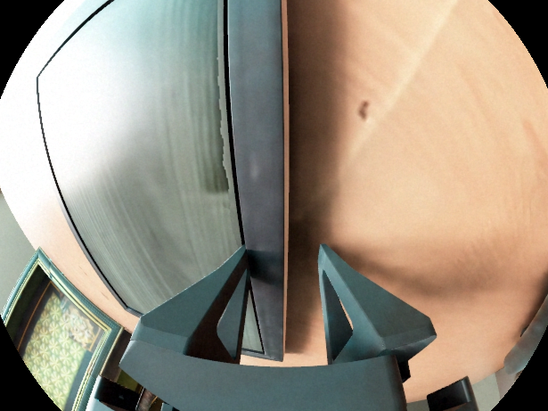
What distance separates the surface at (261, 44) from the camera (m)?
About 0.056 meters.
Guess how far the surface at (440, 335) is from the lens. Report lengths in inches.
About 6.2 inches.
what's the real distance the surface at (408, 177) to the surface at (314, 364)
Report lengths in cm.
About 28.0 centimeters.
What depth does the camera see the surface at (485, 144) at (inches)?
About 2.5 inches.
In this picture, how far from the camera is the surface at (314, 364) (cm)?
About 22.7 centimeters.
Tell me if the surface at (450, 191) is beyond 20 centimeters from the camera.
No.
